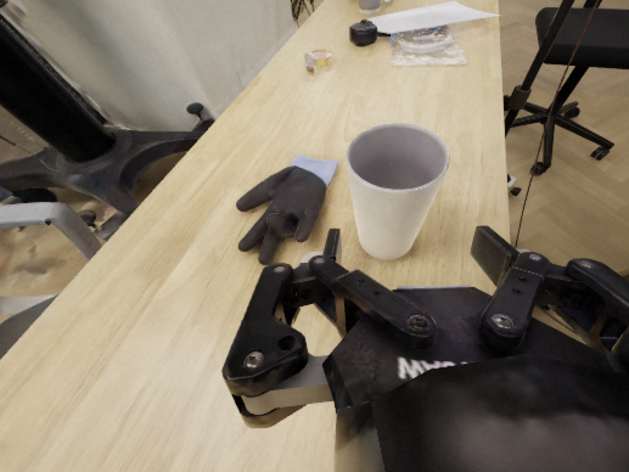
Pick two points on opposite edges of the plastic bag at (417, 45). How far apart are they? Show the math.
Actual size ≈ 15.3 cm
Edge pixels: (390, 46), (458, 44)
Apparent size = sqrt((458 - 390)^2 + (46 - 44)^2) = 68 px
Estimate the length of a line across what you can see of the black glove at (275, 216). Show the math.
Actual size ≈ 17.1 cm
Edge pixels: (238, 244), (335, 172)
Apparent size = sqrt((335 - 238)^2 + (244 - 172)^2) = 121 px
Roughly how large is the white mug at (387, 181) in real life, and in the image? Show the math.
Actual size ≈ 12.7 cm
Edge pixels: (360, 241), (413, 124)
Apparent size = sqrt((413 - 360)^2 + (241 - 124)^2) = 128 px
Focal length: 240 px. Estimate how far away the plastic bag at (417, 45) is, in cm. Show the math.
Depth = focal length * actual size / apparent size = 240 * 15.3 / 68 = 54.0 cm
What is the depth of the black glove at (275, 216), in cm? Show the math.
Depth = focal length * actual size / apparent size = 240 * 17.1 / 121 = 33.9 cm
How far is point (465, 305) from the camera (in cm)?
8.9
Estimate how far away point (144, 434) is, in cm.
21.8
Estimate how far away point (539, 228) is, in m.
1.082
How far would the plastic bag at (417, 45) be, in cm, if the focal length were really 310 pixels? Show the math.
Depth = focal length * actual size / apparent size = 310 * 15.3 / 68 = 69.8 cm
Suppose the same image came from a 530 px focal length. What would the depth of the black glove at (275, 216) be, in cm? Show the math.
Depth = focal length * actual size / apparent size = 530 * 17.1 / 121 = 74.9 cm
